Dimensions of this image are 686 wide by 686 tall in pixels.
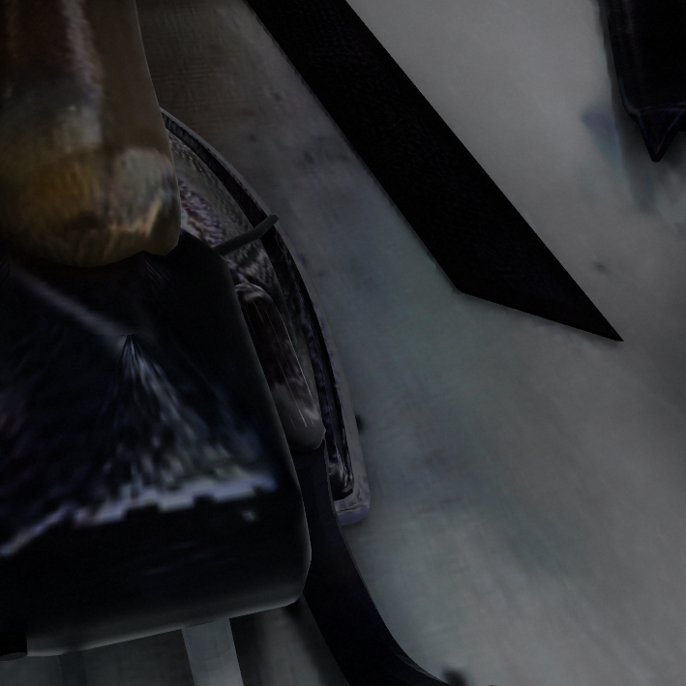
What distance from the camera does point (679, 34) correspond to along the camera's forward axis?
381 mm

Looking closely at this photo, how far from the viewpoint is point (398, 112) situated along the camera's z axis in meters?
0.355

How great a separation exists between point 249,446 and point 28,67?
9.3 centimetres

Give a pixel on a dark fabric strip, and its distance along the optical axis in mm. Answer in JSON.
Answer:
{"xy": [397, 147], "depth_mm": 343}

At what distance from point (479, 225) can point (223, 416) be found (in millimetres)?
202

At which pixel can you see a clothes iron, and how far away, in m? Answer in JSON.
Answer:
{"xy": [42, 443], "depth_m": 0.138}

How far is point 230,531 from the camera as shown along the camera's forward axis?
0.145 metres

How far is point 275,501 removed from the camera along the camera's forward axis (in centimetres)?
14.5

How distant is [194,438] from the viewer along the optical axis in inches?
5.61

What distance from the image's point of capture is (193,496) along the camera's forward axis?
0.467ft

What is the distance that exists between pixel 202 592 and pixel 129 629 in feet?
0.067

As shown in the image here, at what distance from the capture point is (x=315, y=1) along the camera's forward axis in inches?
15.51

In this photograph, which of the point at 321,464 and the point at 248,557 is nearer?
the point at 248,557

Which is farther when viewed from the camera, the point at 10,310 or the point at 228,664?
the point at 228,664

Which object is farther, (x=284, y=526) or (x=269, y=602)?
(x=269, y=602)

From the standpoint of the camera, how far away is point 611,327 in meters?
0.299

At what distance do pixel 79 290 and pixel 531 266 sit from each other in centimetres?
20.5

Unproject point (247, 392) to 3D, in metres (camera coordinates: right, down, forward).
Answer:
(-0.018, 0.009, 0.152)

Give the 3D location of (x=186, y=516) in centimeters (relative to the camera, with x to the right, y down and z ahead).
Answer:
(-2.8, 3.1, 14.3)
